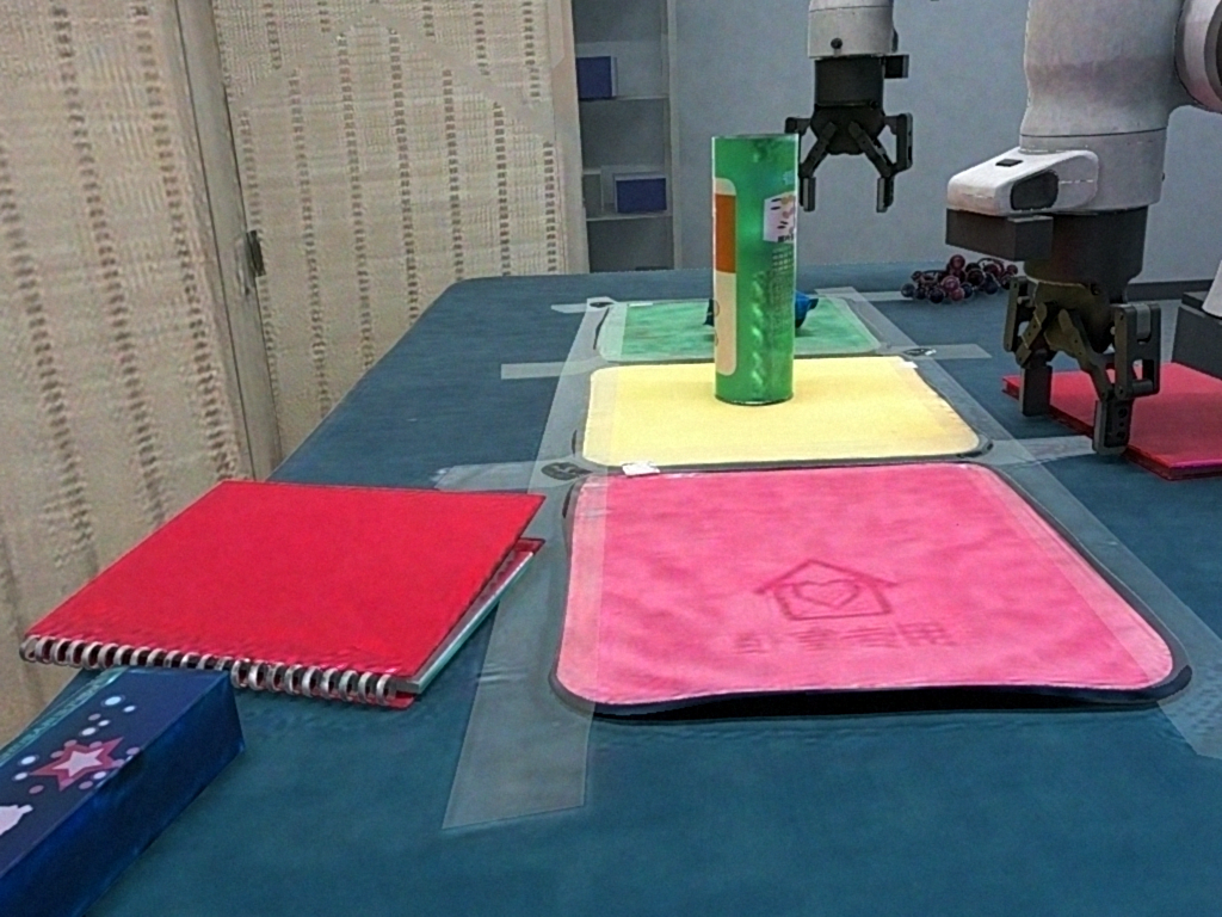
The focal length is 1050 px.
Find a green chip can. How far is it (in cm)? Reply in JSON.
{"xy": [766, 250], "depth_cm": 81.4}
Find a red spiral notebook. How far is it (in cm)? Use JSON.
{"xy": [406, 579], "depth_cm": 54.7}
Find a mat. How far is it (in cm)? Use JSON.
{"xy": [1111, 577], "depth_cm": 53.9}
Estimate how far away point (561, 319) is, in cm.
123.1
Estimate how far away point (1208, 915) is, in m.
0.33
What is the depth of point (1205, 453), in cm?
68.9
